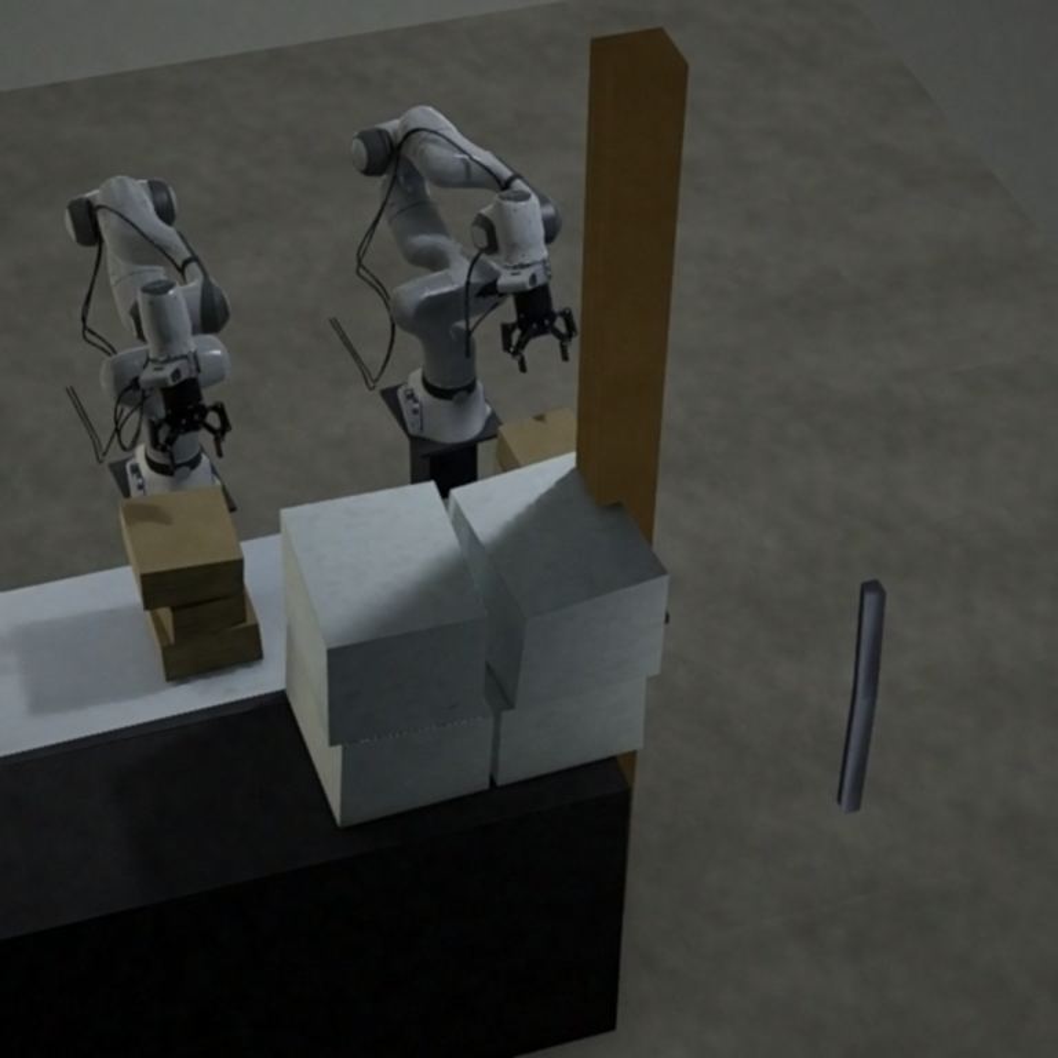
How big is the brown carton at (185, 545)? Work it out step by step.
Real span ≈ 21.0 cm
Edge pixels: (128, 556), (236, 536)
Span in the image = √((236 − 128)² + (556 − 536)²) = 110 px
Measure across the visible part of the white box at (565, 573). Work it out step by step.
Real span ≈ 43.0 cm
Edge pixels: (536, 464), (597, 688)
Span in the image = √((597 − 536)² + (688 − 464)²) = 232 px
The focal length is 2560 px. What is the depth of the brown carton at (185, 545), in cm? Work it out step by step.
Distance = focal length × real span ÷ span in the image = 2560 × 21.0 ÷ 110 = 488.7 cm
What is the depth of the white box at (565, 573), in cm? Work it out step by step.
Distance = focal length × real span ÷ span in the image = 2560 × 43.0 ÷ 232 = 474.5 cm
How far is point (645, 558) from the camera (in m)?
4.539
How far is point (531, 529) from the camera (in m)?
4.606
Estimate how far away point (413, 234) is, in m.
5.231
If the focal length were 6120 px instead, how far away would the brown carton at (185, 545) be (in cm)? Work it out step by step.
Distance = focal length × real span ÷ span in the image = 6120 × 21.0 ÷ 110 = 1168.4 cm
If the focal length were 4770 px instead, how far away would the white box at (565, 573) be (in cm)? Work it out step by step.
Distance = focal length × real span ÷ span in the image = 4770 × 43.0 ÷ 232 = 884.1 cm
